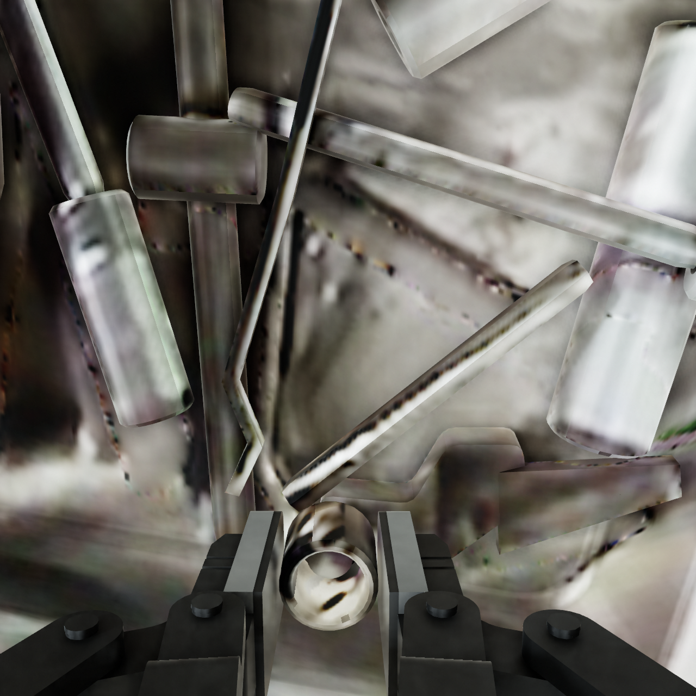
Measured from the camera, the surface at [424, 464] is 7.9 inches away.
Measured in 3D, the distance from the surface at [184, 256] to the surface at [308, 215] is 1.3 inches.
The estimated depth of the surface at [503, 413] from the camera is 7.8 inches.
The camera is separated from the surface at [528, 567] by 8.3 inches.
Measured in 3D, the distance from the surface at [424, 464] to the surface at [332, 485] is 1.7 inches.
The estimated depth of the surface at [184, 256] from the camera is 7.5 inches.
